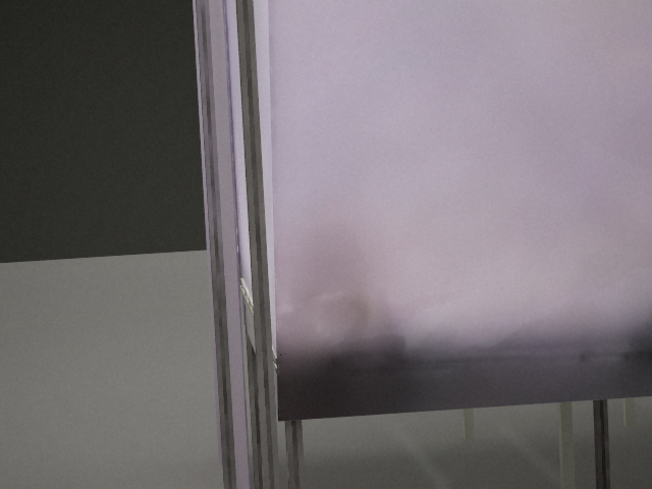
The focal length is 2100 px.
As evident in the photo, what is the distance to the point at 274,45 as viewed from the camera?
3815 mm

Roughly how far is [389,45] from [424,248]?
1.244 feet

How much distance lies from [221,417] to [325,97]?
1446mm

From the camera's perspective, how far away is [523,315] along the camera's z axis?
12.844 feet

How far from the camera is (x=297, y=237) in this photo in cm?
386.2

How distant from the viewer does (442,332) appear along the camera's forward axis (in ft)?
12.816

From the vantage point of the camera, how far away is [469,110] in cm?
386.0

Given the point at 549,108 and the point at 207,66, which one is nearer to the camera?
the point at 549,108

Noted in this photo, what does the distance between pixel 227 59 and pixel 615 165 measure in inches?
61.76

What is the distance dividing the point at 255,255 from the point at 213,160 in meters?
1.204

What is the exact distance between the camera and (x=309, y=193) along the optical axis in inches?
151.71

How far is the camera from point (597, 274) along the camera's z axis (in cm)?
391.8

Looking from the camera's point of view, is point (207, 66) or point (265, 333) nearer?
point (265, 333)

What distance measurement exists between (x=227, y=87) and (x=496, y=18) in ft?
4.851

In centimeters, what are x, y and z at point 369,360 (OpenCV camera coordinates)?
(8.0, 21.5, 390.1)

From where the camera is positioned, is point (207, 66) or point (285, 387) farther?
point (207, 66)

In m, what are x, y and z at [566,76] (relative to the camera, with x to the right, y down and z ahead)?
(0.444, -0.309, 3.869)

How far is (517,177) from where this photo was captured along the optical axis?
3883 millimetres

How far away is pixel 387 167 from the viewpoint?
3.860 metres

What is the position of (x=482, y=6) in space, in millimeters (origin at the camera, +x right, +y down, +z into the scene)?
(286, -435, 3840)

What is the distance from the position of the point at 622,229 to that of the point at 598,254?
0.211 ft
